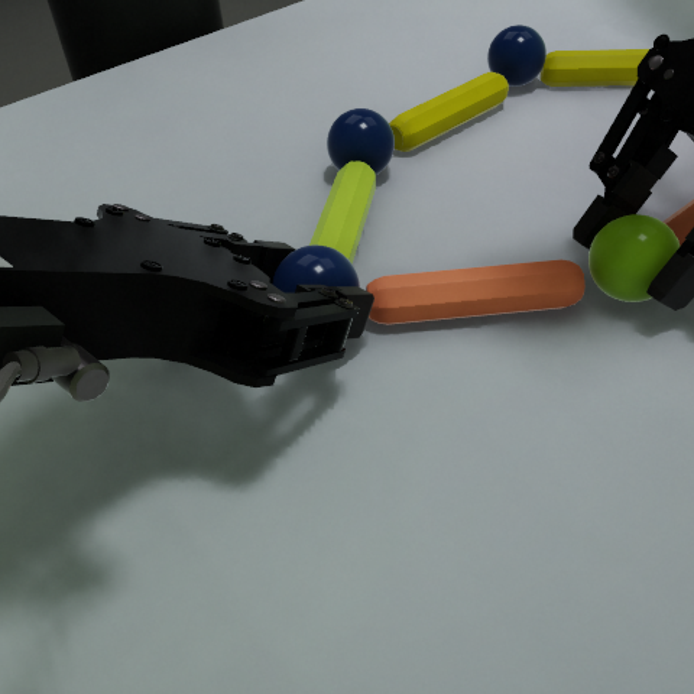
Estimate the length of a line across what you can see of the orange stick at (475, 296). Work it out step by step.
Real size ≈ 1.9 cm
Edges: (473, 267), (478, 316)
Size in the image = √((478 - 473)² + (316 - 267)²) = 49 px
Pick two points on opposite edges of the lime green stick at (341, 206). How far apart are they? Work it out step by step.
Real size ≈ 1.9 cm
Edges: (326, 201), (367, 216)
Size in the image = √((367 - 326)² + (216 - 201)²) = 44 px
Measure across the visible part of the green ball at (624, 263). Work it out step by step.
Real size ≈ 3.3 cm
Edges: (607, 294), (651, 216)
Size in the image = √((651 - 607)² + (294 - 216)²) = 90 px
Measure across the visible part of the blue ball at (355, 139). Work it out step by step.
Real size ≈ 3.2 cm
Edges: (328, 136), (394, 144)
Size in the image = √((394 - 328)² + (144 - 136)²) = 66 px
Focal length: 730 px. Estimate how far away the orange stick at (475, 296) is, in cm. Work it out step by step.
Distance = focal length · real size / size in the image = 730 · 1.9 / 49 = 28.3 cm
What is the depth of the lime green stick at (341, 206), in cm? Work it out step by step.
Distance = focal length · real size / size in the image = 730 · 1.9 / 44 = 31.5 cm
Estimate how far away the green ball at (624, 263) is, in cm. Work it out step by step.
Distance = focal length · real size / size in the image = 730 · 3.3 / 90 = 26.8 cm
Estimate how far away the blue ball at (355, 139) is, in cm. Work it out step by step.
Distance = focal length · real size / size in the image = 730 · 3.2 / 66 = 35.4 cm
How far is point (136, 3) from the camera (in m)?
0.521
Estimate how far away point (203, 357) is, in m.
0.211
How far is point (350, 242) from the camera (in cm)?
31.0
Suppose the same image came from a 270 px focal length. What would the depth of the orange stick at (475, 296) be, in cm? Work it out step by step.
Distance = focal length · real size / size in the image = 270 · 1.9 / 49 = 10.5 cm
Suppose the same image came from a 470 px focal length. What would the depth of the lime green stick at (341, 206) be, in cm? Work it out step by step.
Distance = focal length · real size / size in the image = 470 · 1.9 / 44 = 20.3 cm
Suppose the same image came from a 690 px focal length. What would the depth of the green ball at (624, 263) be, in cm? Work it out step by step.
Distance = focal length · real size / size in the image = 690 · 3.3 / 90 = 25.3 cm
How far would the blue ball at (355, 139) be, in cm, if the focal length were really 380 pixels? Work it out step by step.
Distance = focal length · real size / size in the image = 380 · 3.2 / 66 = 18.4 cm
